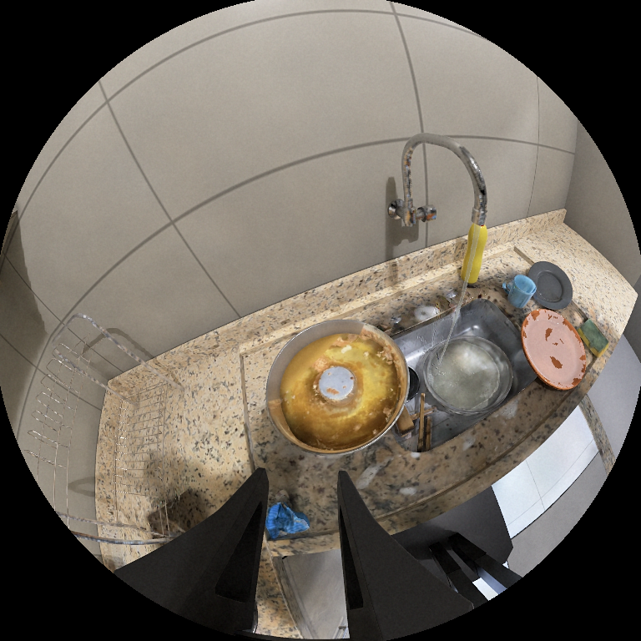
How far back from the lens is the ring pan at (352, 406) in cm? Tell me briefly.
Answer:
Somewhere near 42.8 centimetres.
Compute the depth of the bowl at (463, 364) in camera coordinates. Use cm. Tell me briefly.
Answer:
Estimated at 55.4 centimetres.
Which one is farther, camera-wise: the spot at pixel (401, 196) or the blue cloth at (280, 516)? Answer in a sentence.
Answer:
The spot at pixel (401, 196), it's more distant.
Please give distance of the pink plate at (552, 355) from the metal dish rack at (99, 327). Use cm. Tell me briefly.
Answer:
111.4 centimetres
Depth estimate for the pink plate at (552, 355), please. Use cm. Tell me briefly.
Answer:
Roughly 35.8 centimetres from the viewpoint.
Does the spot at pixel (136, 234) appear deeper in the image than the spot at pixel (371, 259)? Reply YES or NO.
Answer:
NO
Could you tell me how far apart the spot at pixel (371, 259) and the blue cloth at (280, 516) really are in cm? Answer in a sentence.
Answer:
My estimate is 64.4 centimetres.
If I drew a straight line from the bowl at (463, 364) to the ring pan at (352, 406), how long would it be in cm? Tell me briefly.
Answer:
37.5 centimetres or so.
